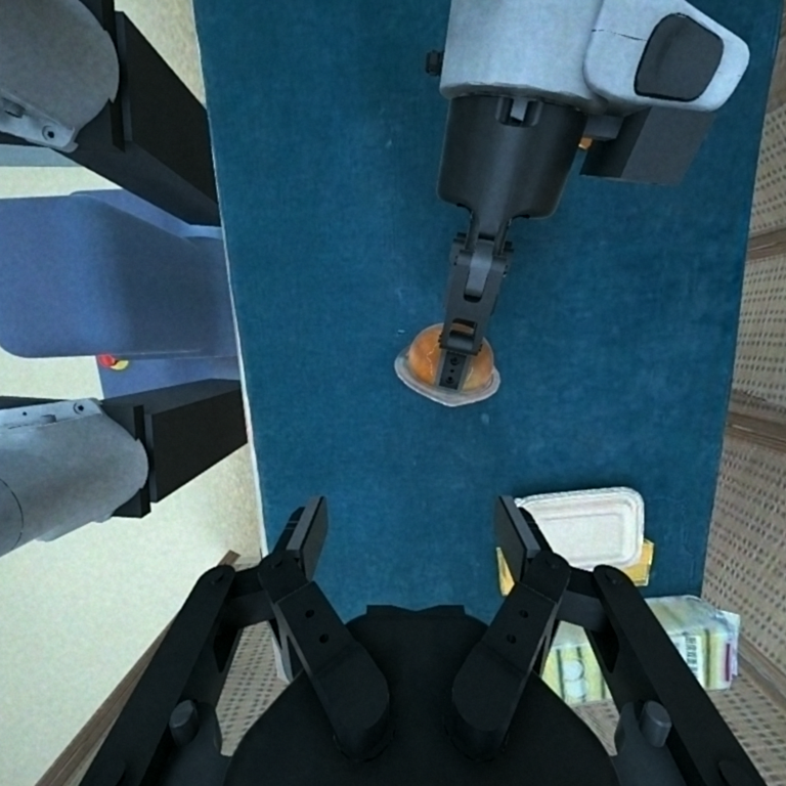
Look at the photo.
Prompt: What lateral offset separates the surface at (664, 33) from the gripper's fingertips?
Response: 4.0 in to the right

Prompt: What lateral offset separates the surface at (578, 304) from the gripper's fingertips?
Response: 9.4 in to the right

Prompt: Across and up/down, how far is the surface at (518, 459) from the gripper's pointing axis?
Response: 6.7 in to the right, 5.0 in down

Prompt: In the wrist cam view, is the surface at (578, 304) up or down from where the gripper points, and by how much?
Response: 3.8 in up

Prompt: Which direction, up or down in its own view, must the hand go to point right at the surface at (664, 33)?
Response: up

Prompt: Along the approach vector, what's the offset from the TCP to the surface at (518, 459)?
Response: 11.0 in

